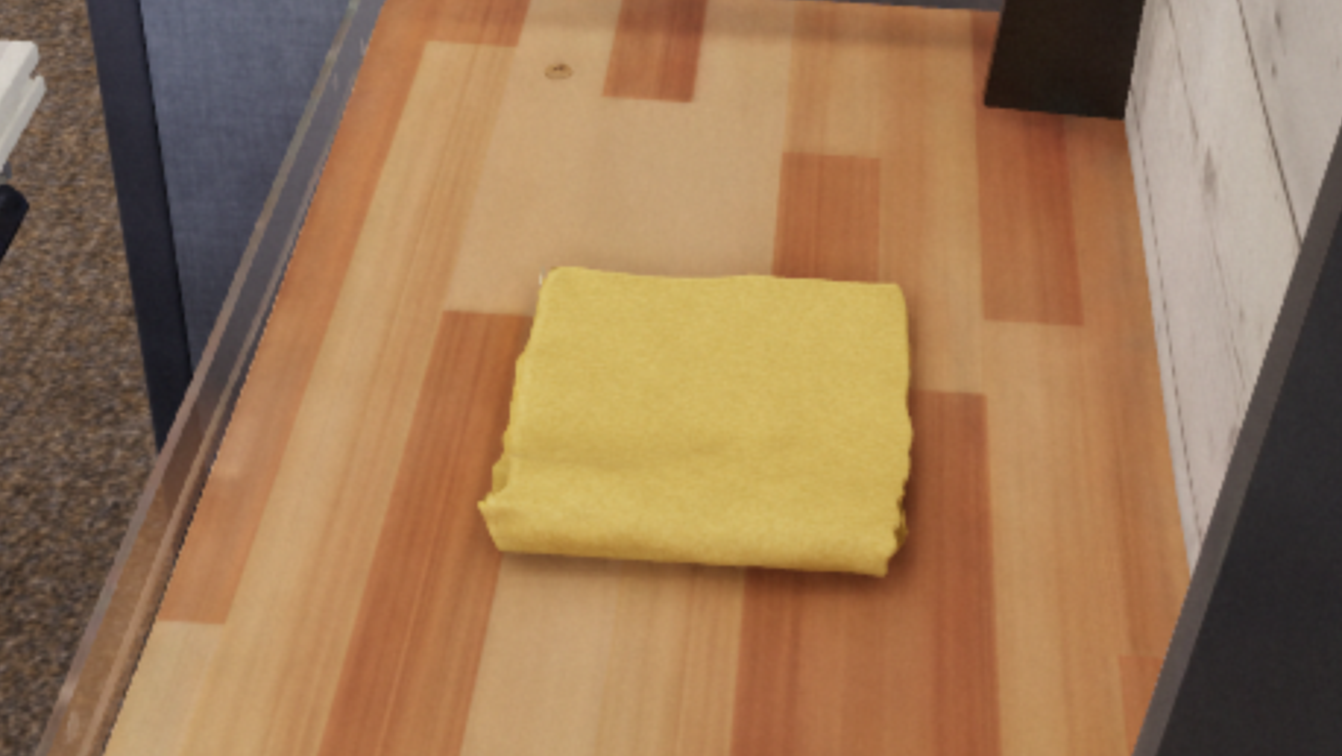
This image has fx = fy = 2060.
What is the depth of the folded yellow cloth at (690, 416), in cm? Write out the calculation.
True size ≈ 10.2 cm
Opposite edges: (510, 405), (910, 431)
Apparent size = sqrt((910 - 510)^2 + (431 - 405)^2) = 401 px
Distance = focal length * true size / apparent size = 2060 * 10.2 / 401 = 52.4 cm
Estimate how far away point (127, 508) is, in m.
1.207
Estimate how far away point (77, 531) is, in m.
1.191
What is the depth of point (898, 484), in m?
0.507
